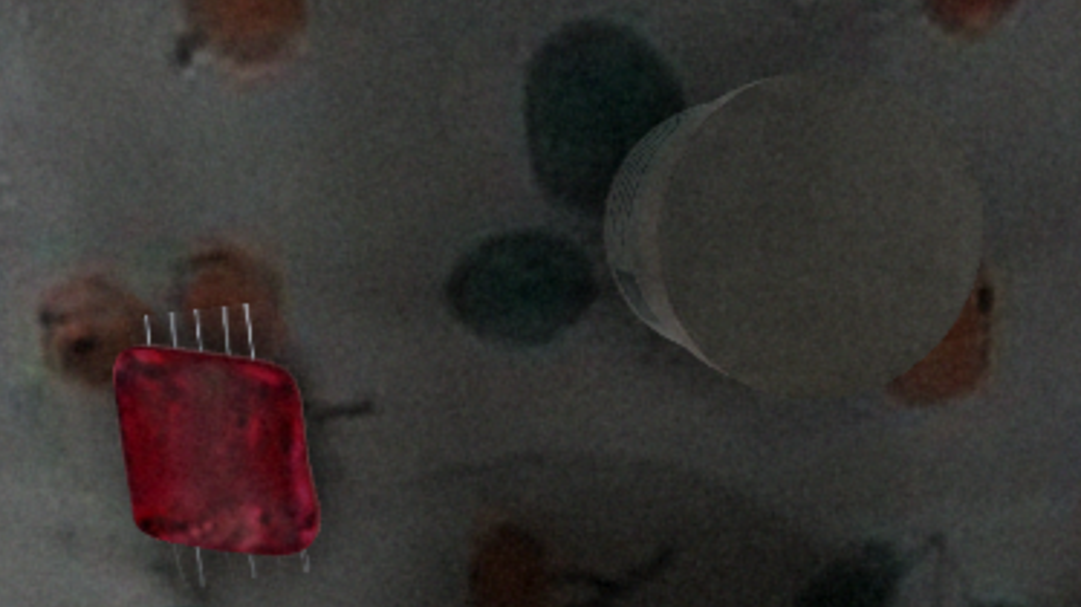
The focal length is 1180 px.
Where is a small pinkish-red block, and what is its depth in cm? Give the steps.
Pixel: (209, 397)
Edges: (191, 309), (237, 580)
Size in the image = √((237 − 191)² + (580 − 309)²) = 275 px
Actual size ≈ 5.4 cm
Distance = focal length × actual size / size in the image = 1180 × 5.4 / 275 = 23.2 cm
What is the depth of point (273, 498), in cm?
22.3
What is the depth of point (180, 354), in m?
0.220
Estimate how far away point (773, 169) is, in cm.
17.9
